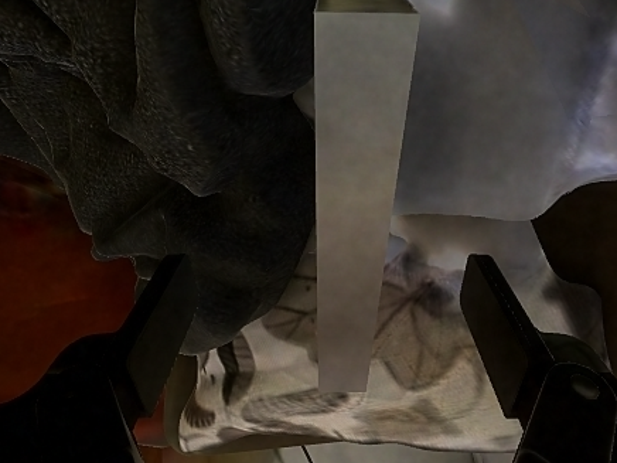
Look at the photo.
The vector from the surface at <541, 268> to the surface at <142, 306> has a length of 29.6 cm.
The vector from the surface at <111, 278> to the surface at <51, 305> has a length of 10.1 cm.
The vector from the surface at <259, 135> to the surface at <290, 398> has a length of 23.0 cm.
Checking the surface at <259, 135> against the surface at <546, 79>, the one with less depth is the surface at <546, 79>.
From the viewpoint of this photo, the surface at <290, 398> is 34.2 cm away.
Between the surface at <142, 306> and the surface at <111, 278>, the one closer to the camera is the surface at <142, 306>.
